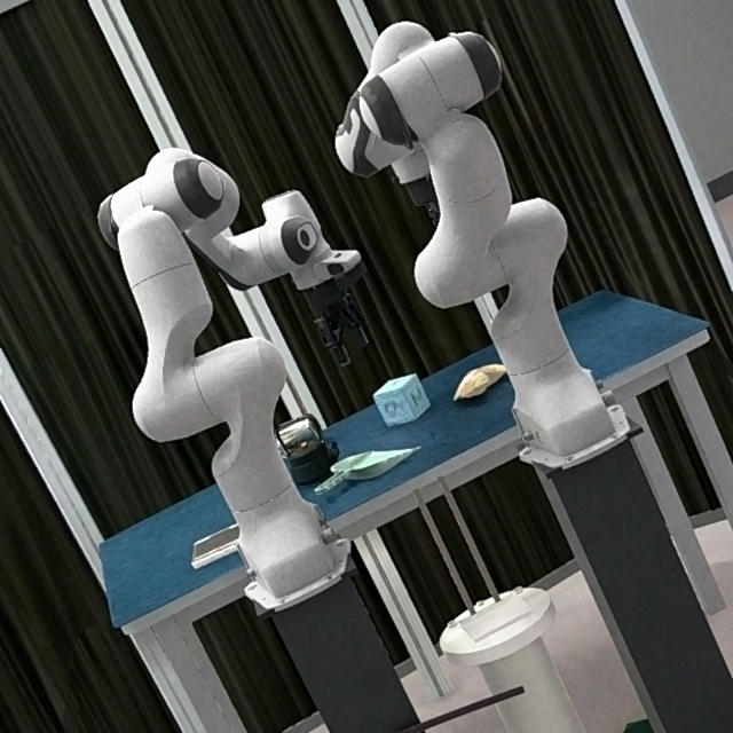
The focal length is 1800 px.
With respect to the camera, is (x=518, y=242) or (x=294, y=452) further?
(x=294, y=452)

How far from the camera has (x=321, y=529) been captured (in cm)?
288.0

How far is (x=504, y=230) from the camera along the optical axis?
2837 mm

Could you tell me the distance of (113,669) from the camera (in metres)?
3.829

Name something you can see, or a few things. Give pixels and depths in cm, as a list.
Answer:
- light blue cube (408, 401): 345.8 cm
- light green dustpan (364, 465): 332.3 cm
- black kettle (322, 460): 334.6 cm

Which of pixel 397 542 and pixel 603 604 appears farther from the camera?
pixel 397 542

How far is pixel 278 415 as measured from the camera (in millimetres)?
3881

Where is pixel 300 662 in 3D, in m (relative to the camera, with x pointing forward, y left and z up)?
(2.884, 0.106, -0.475)

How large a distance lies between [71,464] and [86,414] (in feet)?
0.360

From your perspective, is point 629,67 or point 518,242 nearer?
point 518,242

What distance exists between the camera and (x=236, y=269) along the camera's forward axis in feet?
10.762

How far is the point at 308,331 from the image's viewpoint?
388.4 centimetres

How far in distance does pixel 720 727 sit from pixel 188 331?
3.650 ft

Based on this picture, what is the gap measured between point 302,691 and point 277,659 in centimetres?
9.6

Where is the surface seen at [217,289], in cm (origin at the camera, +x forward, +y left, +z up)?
(381.4, 31.7, 16.4)

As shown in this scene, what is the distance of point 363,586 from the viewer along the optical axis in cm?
397.6

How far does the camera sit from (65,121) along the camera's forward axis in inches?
145.11

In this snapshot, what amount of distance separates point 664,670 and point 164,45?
166.7cm
